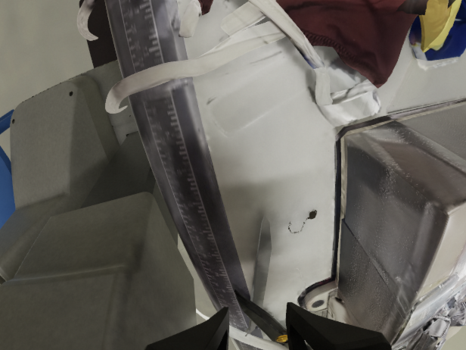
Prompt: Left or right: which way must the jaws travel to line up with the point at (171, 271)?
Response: Left

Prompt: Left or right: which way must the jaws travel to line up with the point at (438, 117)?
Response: Right

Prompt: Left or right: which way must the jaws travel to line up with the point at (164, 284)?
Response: Left

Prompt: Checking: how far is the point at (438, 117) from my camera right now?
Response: Approximately 14.9 cm

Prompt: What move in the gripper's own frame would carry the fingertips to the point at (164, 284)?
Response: 8.5 cm to the left, 3.0 cm down, 8.4 cm forward

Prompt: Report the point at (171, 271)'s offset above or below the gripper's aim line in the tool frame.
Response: 3.3 cm down

